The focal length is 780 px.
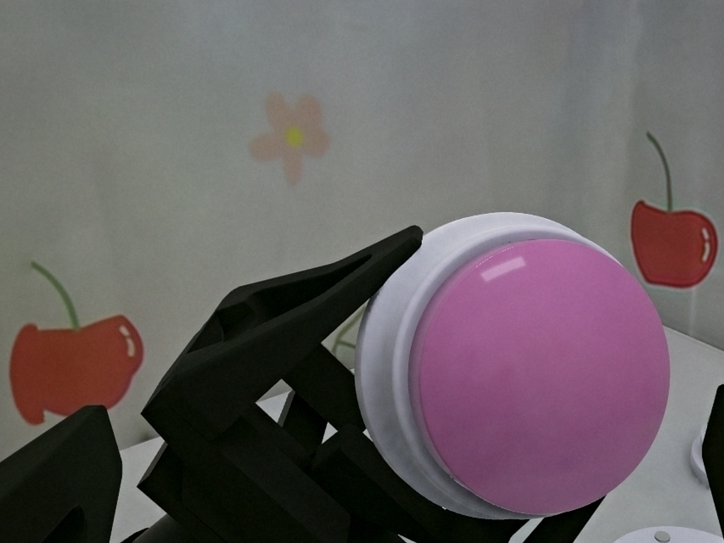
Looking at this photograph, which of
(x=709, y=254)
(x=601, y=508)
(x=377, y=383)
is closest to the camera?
(x=377, y=383)

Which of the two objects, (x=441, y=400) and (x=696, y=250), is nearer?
(x=441, y=400)

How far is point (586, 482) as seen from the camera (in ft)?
0.640

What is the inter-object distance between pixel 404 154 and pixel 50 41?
0.967 ft

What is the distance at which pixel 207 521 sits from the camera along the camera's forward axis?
222mm

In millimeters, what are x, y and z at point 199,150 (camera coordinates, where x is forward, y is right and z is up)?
(574, -121, 89)

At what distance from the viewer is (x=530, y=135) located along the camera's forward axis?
0.733 meters

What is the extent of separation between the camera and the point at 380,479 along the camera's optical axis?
0.880 ft

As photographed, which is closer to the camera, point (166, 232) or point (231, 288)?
point (166, 232)

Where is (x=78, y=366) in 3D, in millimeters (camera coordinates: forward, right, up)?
(587, -214, -72)

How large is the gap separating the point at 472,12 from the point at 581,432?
535 mm

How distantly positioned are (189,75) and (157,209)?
0.333ft

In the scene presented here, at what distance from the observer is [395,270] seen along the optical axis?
0.213m

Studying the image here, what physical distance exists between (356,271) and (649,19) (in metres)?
0.573

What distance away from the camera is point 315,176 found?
634mm

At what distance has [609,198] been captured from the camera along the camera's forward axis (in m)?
0.776

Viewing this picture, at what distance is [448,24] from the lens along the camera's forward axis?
649mm
